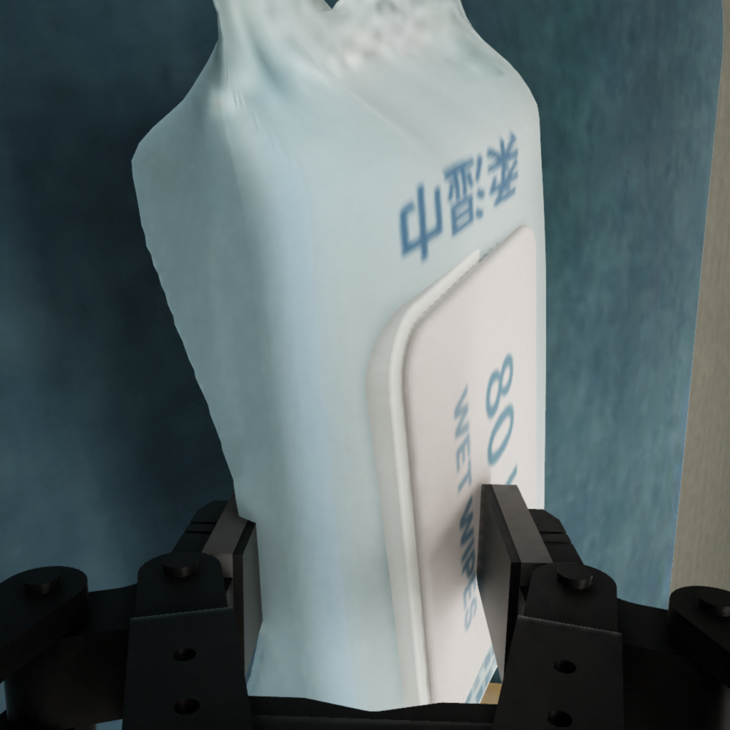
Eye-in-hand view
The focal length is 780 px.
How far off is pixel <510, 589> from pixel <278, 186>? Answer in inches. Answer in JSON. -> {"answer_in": 2.8}
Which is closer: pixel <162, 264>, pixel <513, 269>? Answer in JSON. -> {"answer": "pixel <162, 264>"}
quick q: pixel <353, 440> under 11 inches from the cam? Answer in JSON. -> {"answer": true}
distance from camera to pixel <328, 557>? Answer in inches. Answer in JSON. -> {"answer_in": 5.0}
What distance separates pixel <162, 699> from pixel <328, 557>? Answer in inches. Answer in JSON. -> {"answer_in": 2.1}
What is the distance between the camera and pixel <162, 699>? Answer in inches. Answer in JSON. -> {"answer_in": 3.0}
